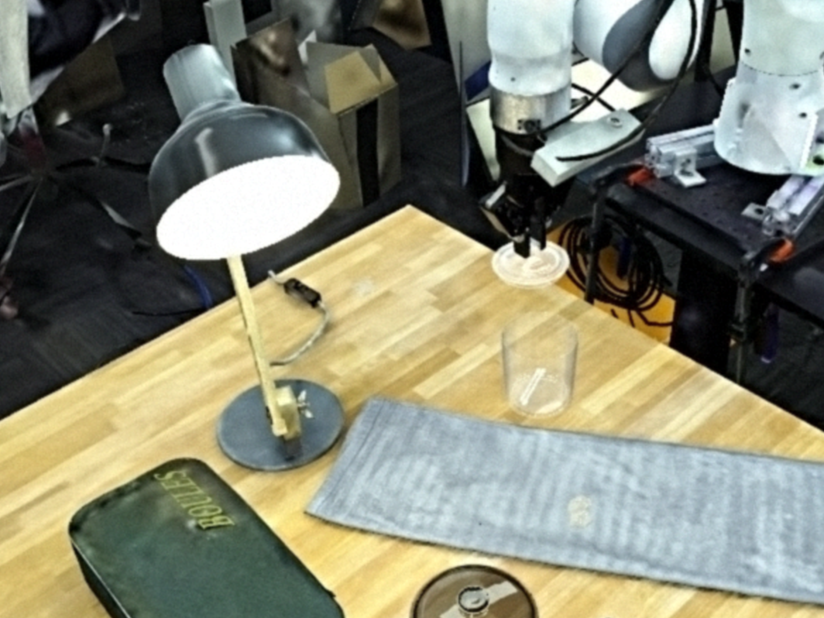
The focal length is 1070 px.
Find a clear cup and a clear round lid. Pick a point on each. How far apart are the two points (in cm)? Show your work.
Clear cup: pixel (546, 383), depth ≈ 120.6 cm
Clear round lid: pixel (553, 268), depth ≈ 126.7 cm
Gap across the image ≈ 13.1 cm
Depth gap = 126.7 − 120.6 = 6.1 cm
Distance = √(gap across the image² + depth gap²) = √(13.1² + 6.1²) = 14.5 cm
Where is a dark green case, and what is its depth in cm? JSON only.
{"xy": [237, 598], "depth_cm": 97.2}
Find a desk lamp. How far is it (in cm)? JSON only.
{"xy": [249, 203], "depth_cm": 95.7}
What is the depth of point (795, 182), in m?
1.456
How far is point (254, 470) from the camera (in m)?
1.203
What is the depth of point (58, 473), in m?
1.214
